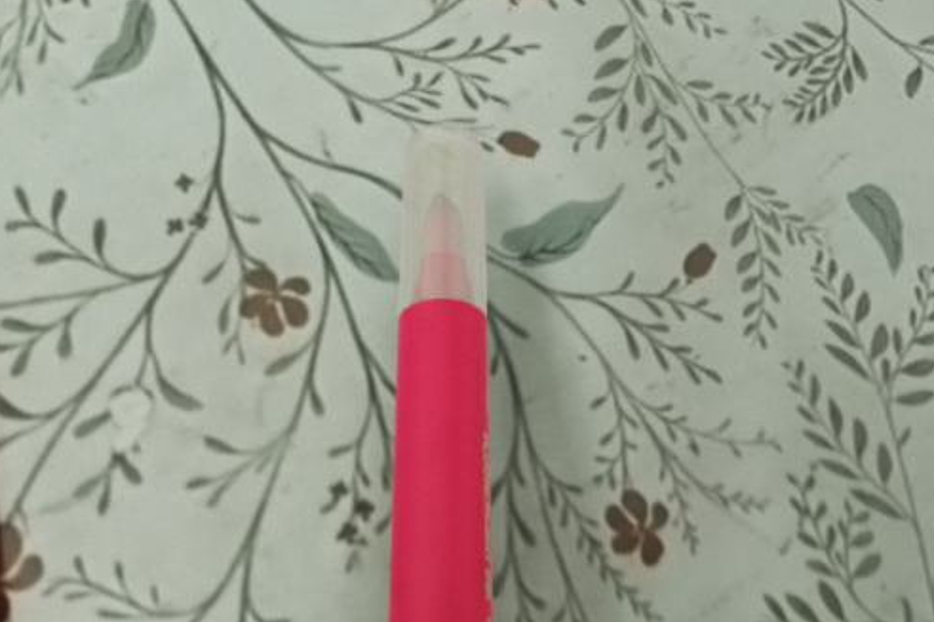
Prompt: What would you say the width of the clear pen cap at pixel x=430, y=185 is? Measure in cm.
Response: ~1.4 cm

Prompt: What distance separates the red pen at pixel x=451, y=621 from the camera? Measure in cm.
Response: ~9.8 cm

